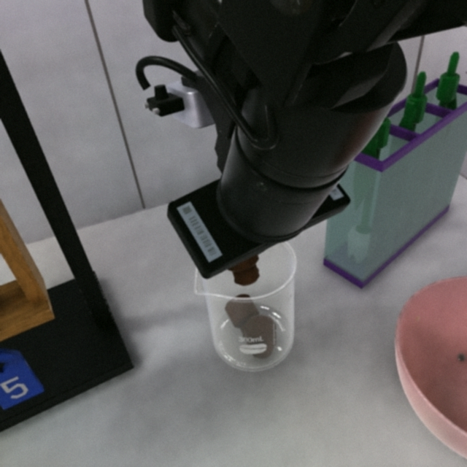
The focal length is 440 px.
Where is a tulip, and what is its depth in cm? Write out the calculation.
Location: (417, 92)
Endpoints: (417, 97), (422, 71)
Size in the image = sqrt((422 - 417)^2 + (97 - 71)^2) = 26 px
Physical size: about 2.2 cm
Depth = focal length * physical size / size in the image = 440 * 2.2 / 26 = 37.2 cm
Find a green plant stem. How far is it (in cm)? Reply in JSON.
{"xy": [411, 109], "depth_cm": 39.2}
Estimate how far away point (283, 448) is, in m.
0.342
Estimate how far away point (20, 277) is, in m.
0.280
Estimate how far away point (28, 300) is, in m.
0.300
